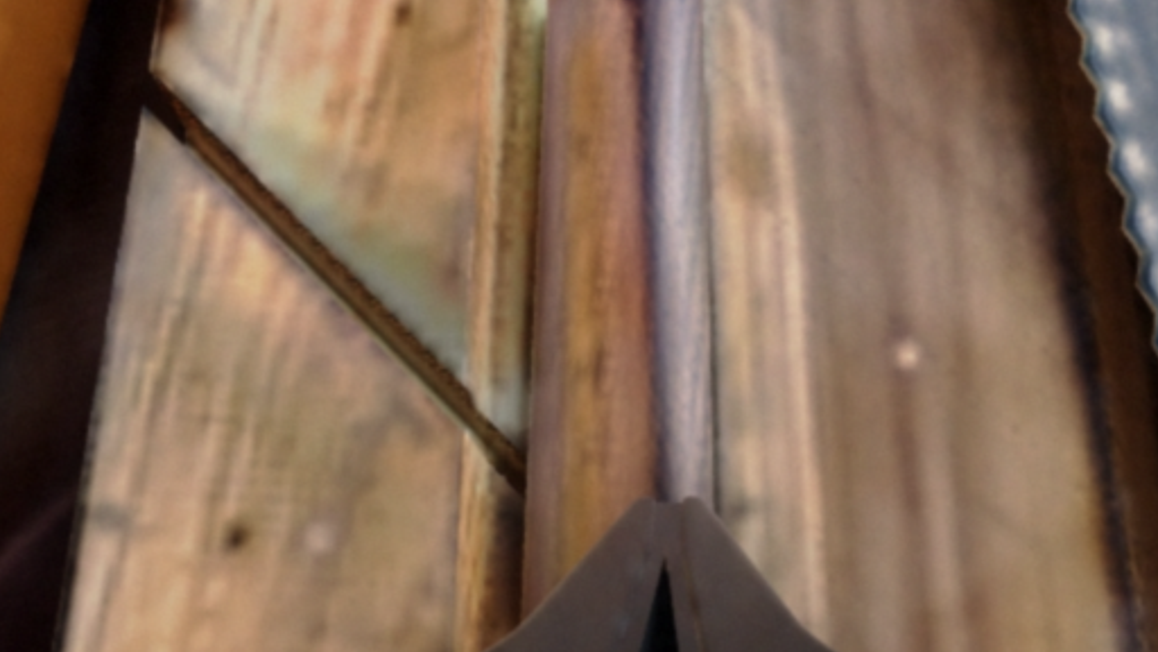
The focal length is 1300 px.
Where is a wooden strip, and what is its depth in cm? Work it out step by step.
Location: (638, 193)
Edges: (533, 300), (710, 307)
Size in pixels = √((710 - 533)² + (307 - 300)²) = 177 px
Actual size ≈ 1.7 cm
Depth = focal length · actual size / size in pixels = 1300 · 1.7 / 177 = 12.5 cm
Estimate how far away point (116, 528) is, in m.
0.112
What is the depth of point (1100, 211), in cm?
12.9
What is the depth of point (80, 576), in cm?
11.1
